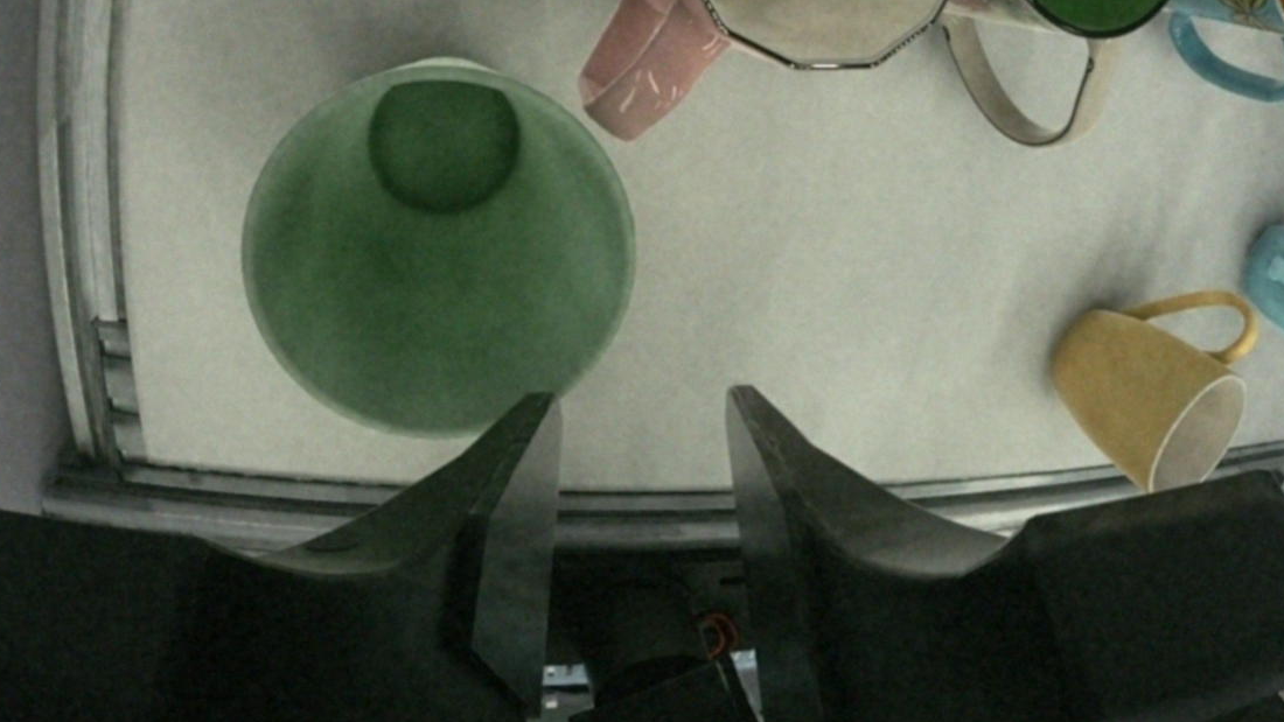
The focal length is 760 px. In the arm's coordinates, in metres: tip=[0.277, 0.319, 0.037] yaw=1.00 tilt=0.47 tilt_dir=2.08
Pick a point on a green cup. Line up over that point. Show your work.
Green cup: at (417, 177)
Spot straight below the gripper: (579, 255)
Error right in the image ≈ -0.046 m
Error up in the image ≈ 0.000 m
Image right, in the arm's axes = (cos(yaw), sin(yaw)) = (cos(1.00), sin(1.00)) = (0.540, 0.841)
Image up, in the arm's axes = (-sin(yaw), cos(yaw)) = (-0.841, 0.540)
Move = error right × image right + error up × image up = -0.046 × (0.540, 0.841) + 0.000 × (-0.841, 0.540) = (-0.025, -0.039) m
Goal = tip + move = (0.277, 0.319) + (-0.025, -0.039) = (0.252, 0.280) m
Length of the move = √((-0.025)² + (-0.039)²) = 0.046 m
Lined up to begin with (within 0.02 m)? 0.046 ≥ 0.02, so no
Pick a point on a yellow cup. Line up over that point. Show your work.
Yellow cup: at (1153, 406)
Spot straight below the gripper: (579, 255)
Error right in the image ≈ 0.277 m
Error up in the image ≈ -0.119 m
Image right, in the arm's axes = (cos(yaw), sin(yaw)) = (cos(1.00), sin(1.00)) = (0.540, 0.841)
Image up, in the arm's axes = (-sin(yaw), cos(yaw)) = (-0.841, 0.540)
Move = error right × image right + error up × image up = 0.277 × (0.540, 0.841) + (-0.119) × (-0.841, 0.540) = (0.250, 0.169) m
Goal = tip + move = (0.277, 0.319) + (0.250, 0.169) = (0.527, 0.488) m
Length of the move = √(0.250² + 0.169²) = 0.302 m
Lined up to begin with (within 0.02 m)? 0.302 ≥ 0.02, so no
